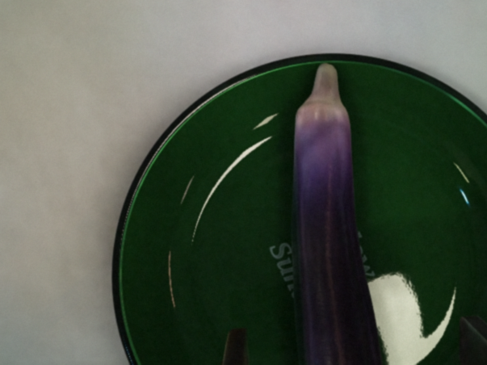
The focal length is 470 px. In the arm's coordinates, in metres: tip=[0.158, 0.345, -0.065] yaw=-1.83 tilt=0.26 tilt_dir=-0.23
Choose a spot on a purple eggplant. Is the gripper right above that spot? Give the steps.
Purple eggplant: at (323, 339)
Spot straight below the gripper: (340, 326)
Offset right in the image ≈ -0.009 m
Offset up in the image ≈ -0.004 m
Image right, in the arm's axes = (cos(yaw), sin(yaw)) = (cos(-1.83), sin(-1.83)) = (-0.256, -0.967)
Image up, in the arm's axes = (-sin(yaw), cos(yaw)) = (0.967, -0.256)
Move = offset right × image right + offset up × image up = -0.009 × (-0.256, -0.967) + (-0.004) × (0.967, -0.256) = (-0.002, 0.010) m
New position = tip + move = (0.158, 0.345) + (-0.002, 0.010) = (0.156, 0.355) m
Distance to move = √((-0.002)² + 0.010²) = 0.010 m
Lined up (within 0.02 m)? 0.010 < 0.02, so yes
